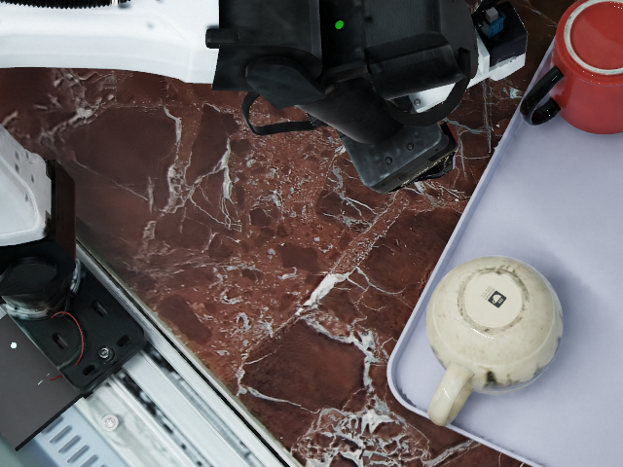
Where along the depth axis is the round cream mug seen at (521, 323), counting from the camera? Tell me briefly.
That's 150 cm.
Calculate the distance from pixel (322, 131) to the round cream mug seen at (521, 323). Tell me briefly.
Looks like 28 cm.
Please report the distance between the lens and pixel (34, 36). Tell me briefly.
It's roughly 122 cm from the lens.
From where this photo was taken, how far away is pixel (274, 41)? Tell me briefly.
Around 123 cm.
